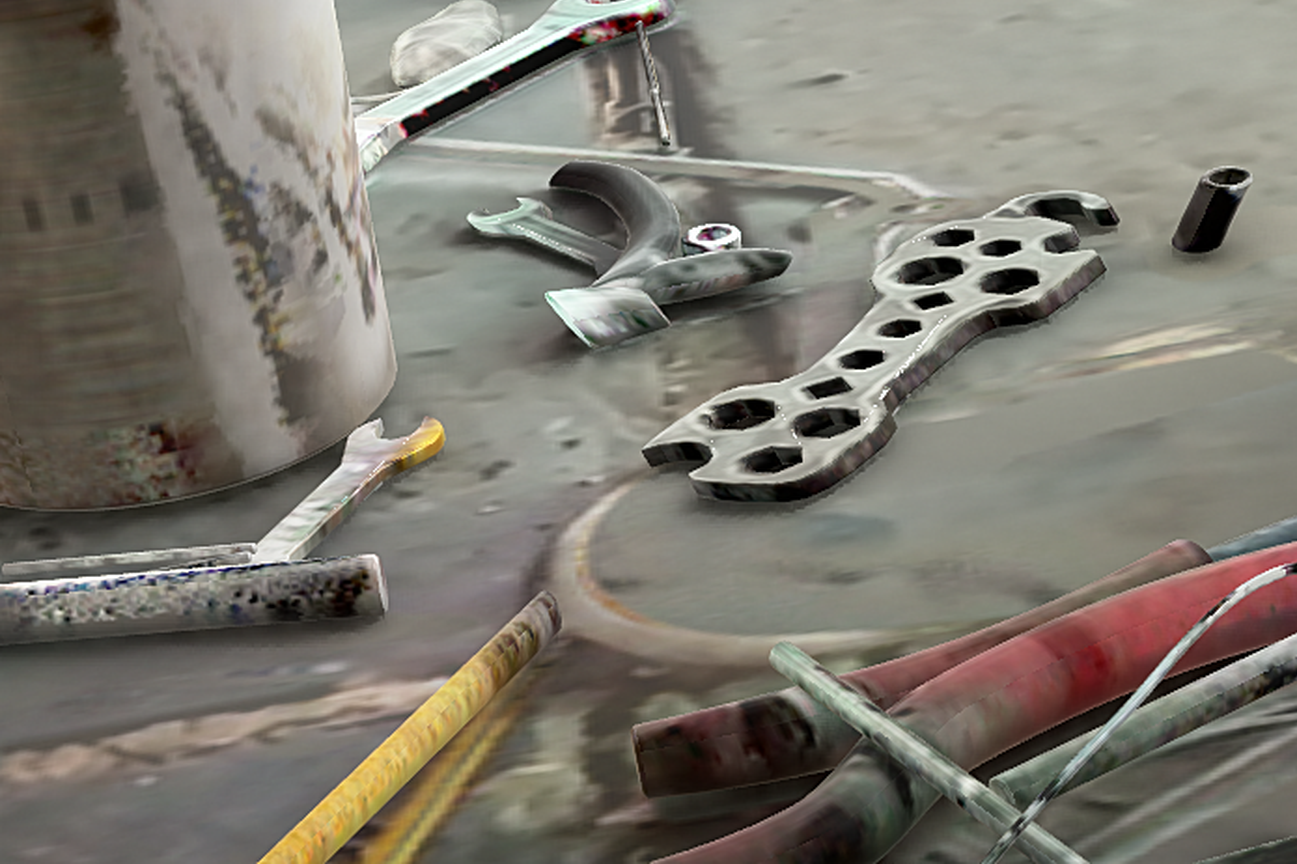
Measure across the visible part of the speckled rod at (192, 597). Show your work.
Actual size ≈ 1.3 cm
Opposite edges: (190, 569), (195, 630)
Size in pixels = √((195 - 190)² + (630 - 569)²) = 61 px
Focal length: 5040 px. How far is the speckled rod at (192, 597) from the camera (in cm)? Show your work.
Depth = focal length · actual size / size in pixels = 5040 · 1.3 / 61 = 107.4 cm
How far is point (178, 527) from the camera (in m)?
1.088
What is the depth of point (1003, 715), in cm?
91.8
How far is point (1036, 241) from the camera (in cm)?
115.3
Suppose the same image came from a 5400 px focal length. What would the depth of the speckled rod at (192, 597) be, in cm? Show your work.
Depth = focal length · actual size / size in pixels = 5400 · 1.3 / 61 = 115.1 cm
